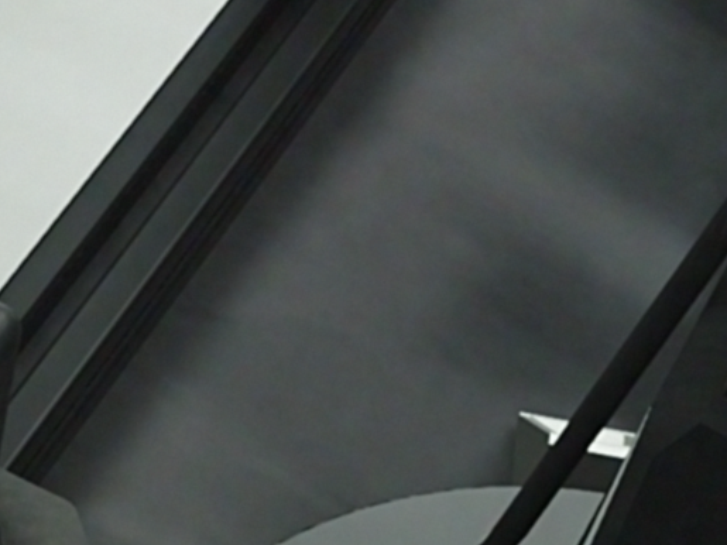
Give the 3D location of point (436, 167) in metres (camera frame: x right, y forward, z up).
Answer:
(0.013, 0.739, 0.019)

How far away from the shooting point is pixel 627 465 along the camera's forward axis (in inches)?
15.57

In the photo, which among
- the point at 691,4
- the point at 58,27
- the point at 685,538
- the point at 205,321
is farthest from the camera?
the point at 58,27

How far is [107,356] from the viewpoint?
0.687 meters

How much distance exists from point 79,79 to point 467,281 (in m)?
1.077

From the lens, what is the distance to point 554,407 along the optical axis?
0.705 m

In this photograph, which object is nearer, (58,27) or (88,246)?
(88,246)

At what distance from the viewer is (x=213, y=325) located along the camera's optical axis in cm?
70.3

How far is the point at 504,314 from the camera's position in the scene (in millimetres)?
717

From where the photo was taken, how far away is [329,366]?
702mm

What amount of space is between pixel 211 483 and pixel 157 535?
1.5 centimetres

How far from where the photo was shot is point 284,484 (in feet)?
2.238

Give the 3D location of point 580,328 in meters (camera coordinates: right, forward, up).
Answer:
(0.038, 0.718, -0.010)

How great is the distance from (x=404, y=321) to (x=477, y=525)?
19.4 centimetres

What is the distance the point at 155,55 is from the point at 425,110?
1.063 meters

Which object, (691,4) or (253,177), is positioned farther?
(691,4)

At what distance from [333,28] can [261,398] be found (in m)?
0.074

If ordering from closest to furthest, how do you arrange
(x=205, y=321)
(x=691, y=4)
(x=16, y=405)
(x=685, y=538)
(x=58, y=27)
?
(x=685, y=538)
(x=16, y=405)
(x=205, y=321)
(x=691, y=4)
(x=58, y=27)

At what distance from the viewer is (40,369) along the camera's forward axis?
0.662 metres

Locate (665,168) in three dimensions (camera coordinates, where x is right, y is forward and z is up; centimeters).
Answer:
(5.5, 74.9, 1.9)

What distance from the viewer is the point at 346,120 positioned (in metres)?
0.743

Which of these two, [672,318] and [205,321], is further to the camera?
[205,321]

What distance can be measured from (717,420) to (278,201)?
1.107 feet
